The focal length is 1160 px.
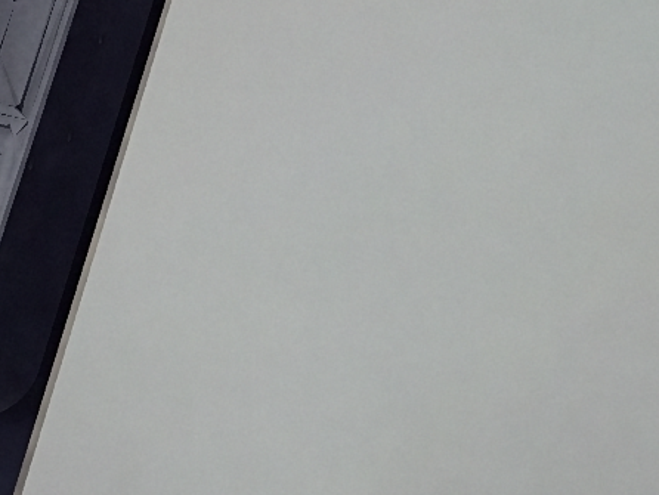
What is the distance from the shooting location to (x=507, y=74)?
0.783ft

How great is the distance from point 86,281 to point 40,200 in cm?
62.0

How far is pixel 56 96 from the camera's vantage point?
2.647 ft

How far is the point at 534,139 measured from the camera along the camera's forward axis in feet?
0.771

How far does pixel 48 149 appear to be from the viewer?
814 mm

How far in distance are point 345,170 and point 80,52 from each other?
64.3 cm

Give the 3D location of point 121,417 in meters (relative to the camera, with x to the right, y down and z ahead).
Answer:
(-0.039, 0.032, 0.219)

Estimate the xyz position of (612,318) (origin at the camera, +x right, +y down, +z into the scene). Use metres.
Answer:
(0.055, 0.014, 0.225)

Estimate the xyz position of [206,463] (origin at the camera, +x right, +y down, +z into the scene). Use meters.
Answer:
(-0.023, 0.040, 0.216)

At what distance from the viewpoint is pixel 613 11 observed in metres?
0.243

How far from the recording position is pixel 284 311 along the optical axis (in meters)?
0.225

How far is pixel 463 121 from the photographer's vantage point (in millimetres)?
236

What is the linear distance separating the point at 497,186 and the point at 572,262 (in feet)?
0.069

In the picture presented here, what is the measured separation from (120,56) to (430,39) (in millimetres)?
739

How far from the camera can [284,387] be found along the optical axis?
0.221 m

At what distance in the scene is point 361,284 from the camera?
226 millimetres

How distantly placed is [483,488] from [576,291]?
1.68 inches
